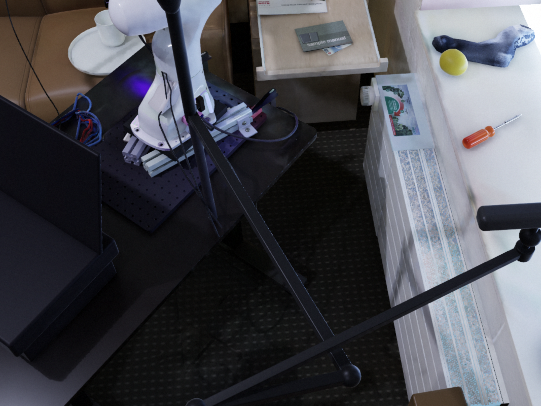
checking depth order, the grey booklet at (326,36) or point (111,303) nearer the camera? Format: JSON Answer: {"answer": "point (111,303)"}
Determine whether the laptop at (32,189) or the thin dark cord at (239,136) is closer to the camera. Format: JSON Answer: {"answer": "laptop"}
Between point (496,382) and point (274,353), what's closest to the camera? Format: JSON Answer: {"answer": "point (496,382)"}
